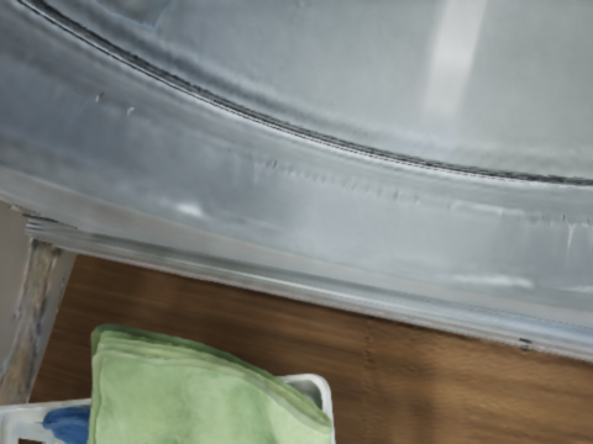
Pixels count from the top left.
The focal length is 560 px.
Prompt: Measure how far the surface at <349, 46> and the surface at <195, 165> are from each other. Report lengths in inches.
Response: Roughly 2.4 inches in a straight line.

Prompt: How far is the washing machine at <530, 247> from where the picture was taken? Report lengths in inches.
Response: Estimated at 7.0 inches.

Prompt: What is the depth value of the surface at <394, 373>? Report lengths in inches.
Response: The camera is 10.2 inches from the surface at <394, 373>.

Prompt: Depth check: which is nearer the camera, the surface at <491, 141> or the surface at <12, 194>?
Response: The surface at <491, 141>, it seems.

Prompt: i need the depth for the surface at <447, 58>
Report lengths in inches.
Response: About 7.1 inches from the camera.

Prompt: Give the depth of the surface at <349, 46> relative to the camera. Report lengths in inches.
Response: Depth: 7.1 inches.

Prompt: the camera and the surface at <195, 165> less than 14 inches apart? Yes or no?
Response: Yes.

